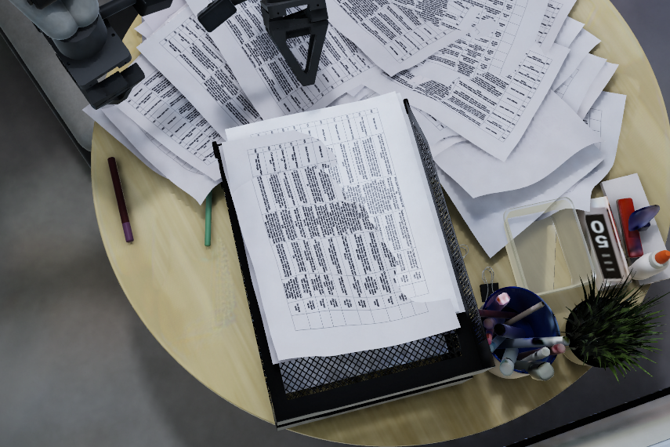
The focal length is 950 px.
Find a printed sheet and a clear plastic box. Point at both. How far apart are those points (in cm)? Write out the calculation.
Printed sheet: at (392, 24), depth ≈ 133.4 cm
Clear plastic box: at (534, 260), depth ≈ 126.1 cm
Offset across the image ≈ 37.0 cm
Depth offset = 133.4 - 126.1 = 7.3 cm
Distance = √(offset across the image² + depth offset²) = √(37.0² + 7.3²) = 37.7 cm
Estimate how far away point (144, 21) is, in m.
1.347
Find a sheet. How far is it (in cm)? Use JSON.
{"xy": [376, 180], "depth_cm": 114.4}
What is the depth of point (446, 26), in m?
1.345
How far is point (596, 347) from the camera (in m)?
1.107
